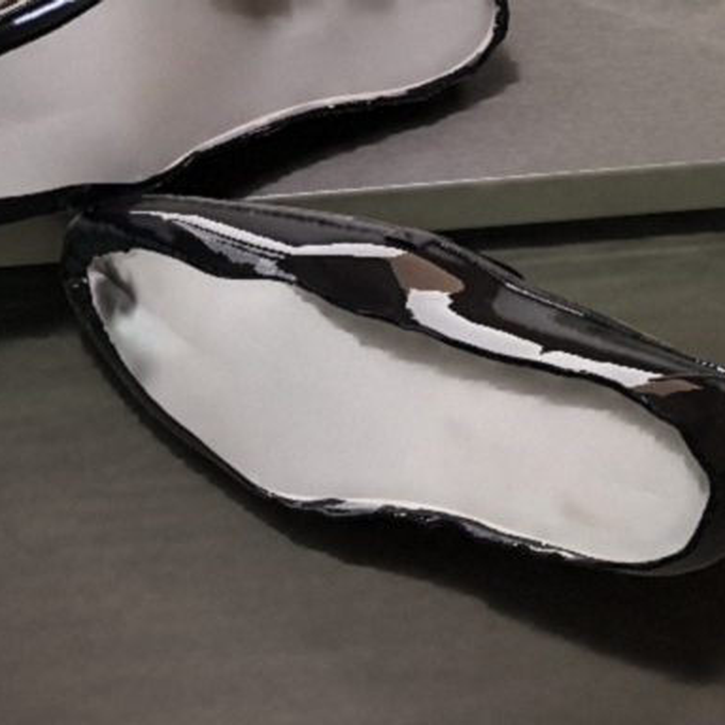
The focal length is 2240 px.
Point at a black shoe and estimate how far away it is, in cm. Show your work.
Position in the image: (338, 323)
Endpoints: (403, 520), (458, 245)
Size in the image = sqrt((458 - 403)^2 + (520 - 245)^2) = 280 px
Physical size ≈ 9.5 cm
Distance from the camera = focal length * physical size / size in the image = 2240 * 9.5 / 280 = 76.0 cm
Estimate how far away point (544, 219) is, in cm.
84.0
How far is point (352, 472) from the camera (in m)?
0.729
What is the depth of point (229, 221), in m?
0.744
